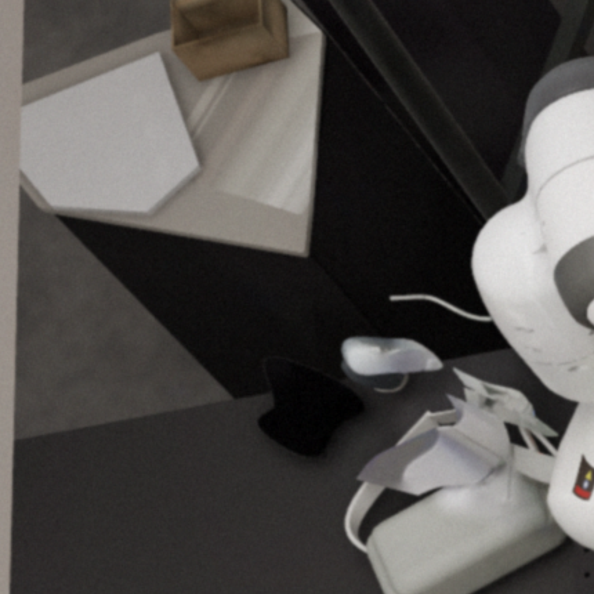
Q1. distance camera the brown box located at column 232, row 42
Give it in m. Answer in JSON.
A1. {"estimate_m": 4.44}

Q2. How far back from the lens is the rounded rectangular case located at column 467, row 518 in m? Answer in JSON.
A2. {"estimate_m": 4.02}

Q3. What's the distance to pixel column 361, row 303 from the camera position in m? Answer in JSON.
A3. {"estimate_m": 4.47}

